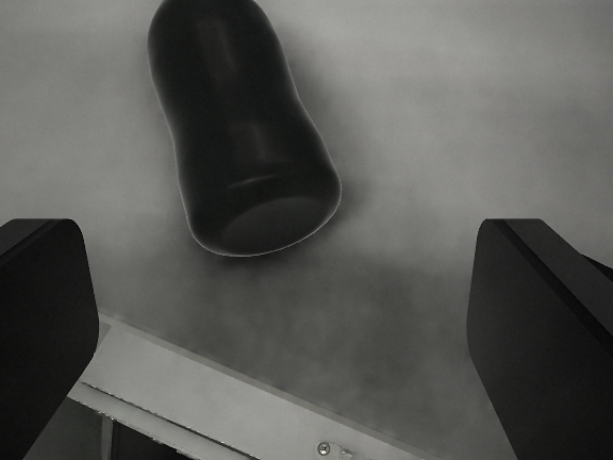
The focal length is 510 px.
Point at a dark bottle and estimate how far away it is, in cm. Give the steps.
Pixel: (246, 96)
Edges: (171, 137), (303, 104)
Size in the image = √((303 - 171)² + (137 - 104)²) = 136 px
Physical size ≈ 2.7 cm
Depth = focal length × physical size / size in the image = 510 × 2.7 / 136 = 10.1 cm
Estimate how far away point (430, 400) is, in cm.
10.4
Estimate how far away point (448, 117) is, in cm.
13.9
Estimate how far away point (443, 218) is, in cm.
12.4
